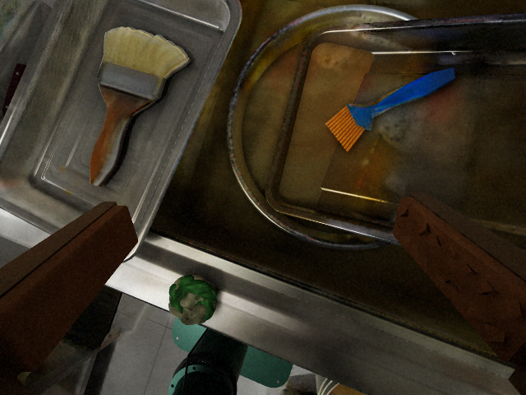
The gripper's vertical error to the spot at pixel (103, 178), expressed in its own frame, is 2.4 in down.
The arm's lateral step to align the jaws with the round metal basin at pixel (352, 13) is 5.2 in to the right.
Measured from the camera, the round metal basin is 13.5 in away.
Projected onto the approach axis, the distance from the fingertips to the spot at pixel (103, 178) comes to 7.5 in.
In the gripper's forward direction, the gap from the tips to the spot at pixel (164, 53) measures 9.7 in.
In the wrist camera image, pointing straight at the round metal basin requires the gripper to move up.
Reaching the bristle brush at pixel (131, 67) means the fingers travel 5.8 in to the left, 2.0 in up and 9.6 in forward.
